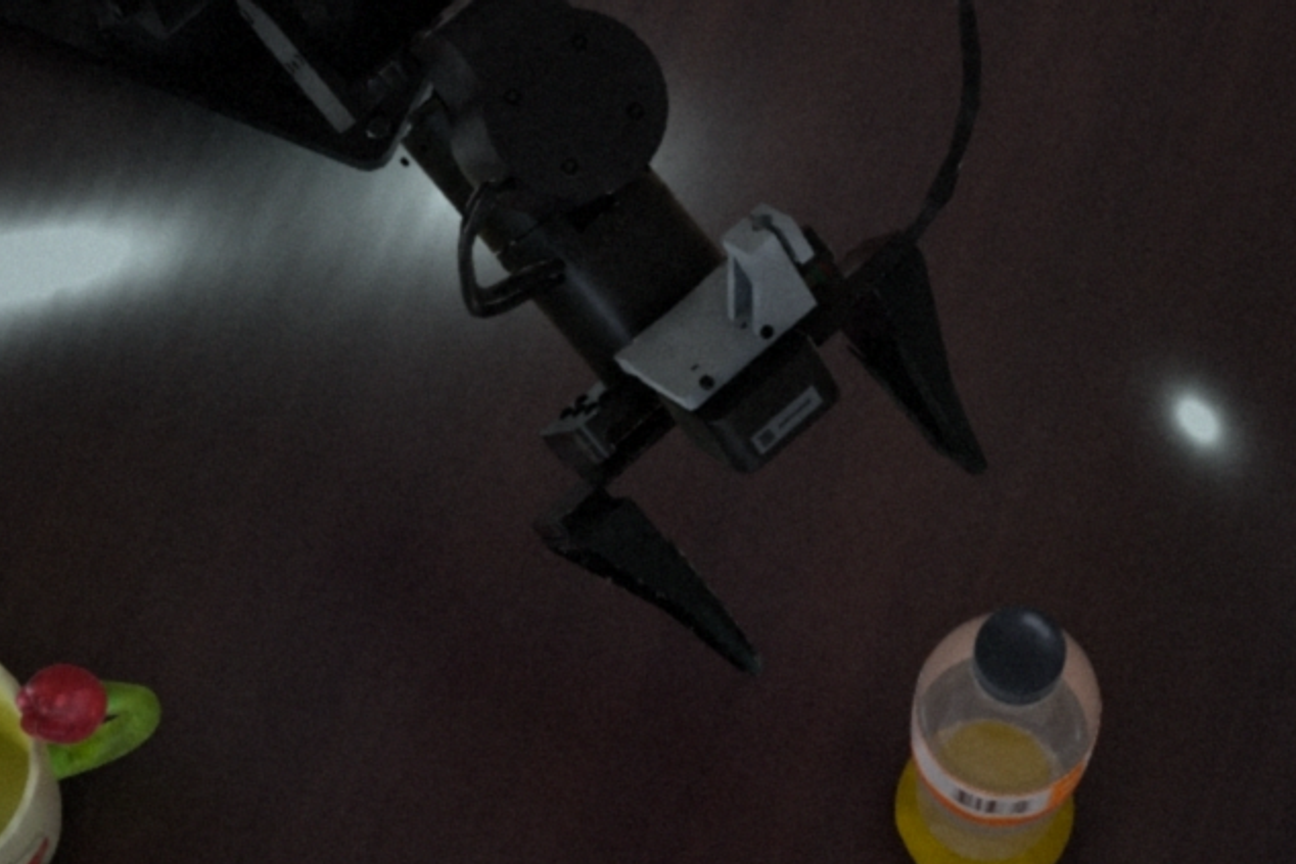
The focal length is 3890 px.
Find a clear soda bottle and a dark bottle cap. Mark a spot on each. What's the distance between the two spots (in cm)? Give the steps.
Clear soda bottle: pixel (955, 805), depth ≈ 129.8 cm
Dark bottle cap: pixel (1023, 652), depth ≈ 120.6 cm
Offset across the image ≈ 5.7 cm
Depth offset = 129.8 − 120.6 = 9.2 cm
Straight-line distance = √(offset across the image² + depth offset²) = √(5.7² + 9.2²) = 10.8 cm
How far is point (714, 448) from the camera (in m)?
1.174
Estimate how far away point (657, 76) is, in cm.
115.6
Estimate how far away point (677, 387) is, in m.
1.169
